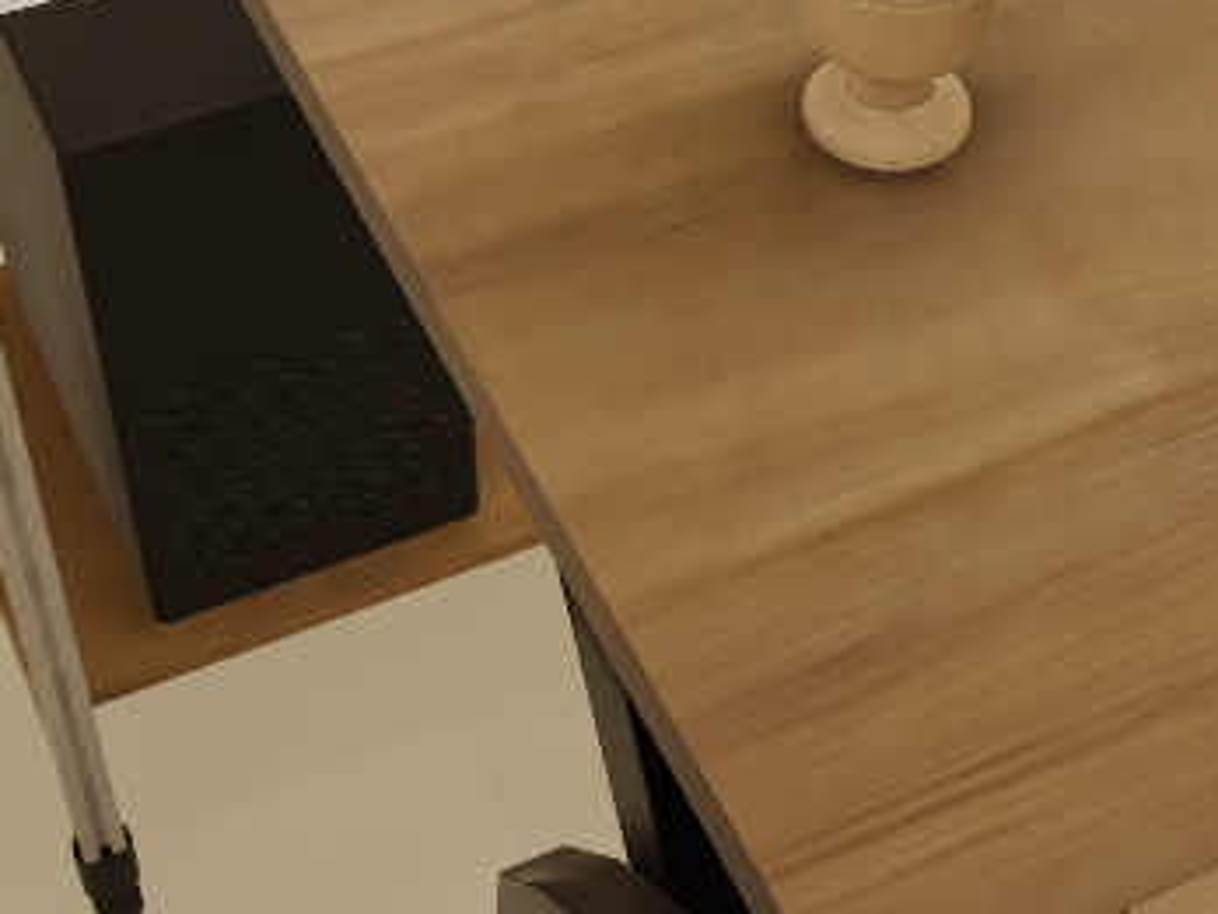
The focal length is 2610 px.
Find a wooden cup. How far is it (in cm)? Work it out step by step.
Position in the image: (883, 29)
Opposite edges: (802, 22), (993, 22)
Size in pixels = 993 − 802 = 191 px
True size ≈ 4.4 cm
Distance = focal length × true size ÷ size in pixels = 2610 × 4.4 ÷ 191 = 60.1 cm
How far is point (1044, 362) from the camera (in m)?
0.59
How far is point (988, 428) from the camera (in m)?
0.57
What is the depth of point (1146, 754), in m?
0.52
